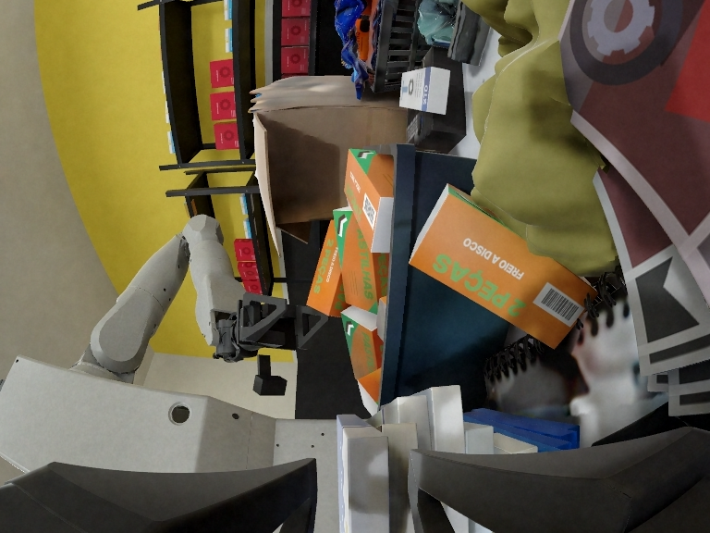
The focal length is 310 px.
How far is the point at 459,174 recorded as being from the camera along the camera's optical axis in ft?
0.65

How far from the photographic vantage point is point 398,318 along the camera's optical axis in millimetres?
226

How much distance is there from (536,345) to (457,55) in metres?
0.30

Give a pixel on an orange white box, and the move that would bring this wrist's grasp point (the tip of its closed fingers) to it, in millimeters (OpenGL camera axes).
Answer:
(451, 250), offset (46, 70, -73)

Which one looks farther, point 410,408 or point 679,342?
point 410,408

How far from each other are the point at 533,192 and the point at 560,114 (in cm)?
2.9

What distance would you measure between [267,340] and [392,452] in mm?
351

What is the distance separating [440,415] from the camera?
0.11 m

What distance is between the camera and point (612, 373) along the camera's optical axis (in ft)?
0.37

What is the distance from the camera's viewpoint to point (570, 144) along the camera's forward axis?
8.3cm

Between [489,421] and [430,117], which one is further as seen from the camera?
[430,117]

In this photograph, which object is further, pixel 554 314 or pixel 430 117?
pixel 430 117

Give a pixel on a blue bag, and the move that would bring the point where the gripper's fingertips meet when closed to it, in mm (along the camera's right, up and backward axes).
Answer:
(362, 74), offset (9, 340, -314)

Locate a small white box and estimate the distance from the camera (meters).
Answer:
[434, 90], 0.276 meters

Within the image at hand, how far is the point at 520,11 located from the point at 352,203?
0.20 metres

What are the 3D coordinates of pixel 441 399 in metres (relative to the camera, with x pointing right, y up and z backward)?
(0.033, -0.051, -0.109)

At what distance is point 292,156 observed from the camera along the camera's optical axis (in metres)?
0.47

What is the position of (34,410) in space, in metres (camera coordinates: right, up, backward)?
(-0.466, -0.209, -0.240)

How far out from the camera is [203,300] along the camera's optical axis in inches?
21.69

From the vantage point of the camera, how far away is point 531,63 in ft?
0.25
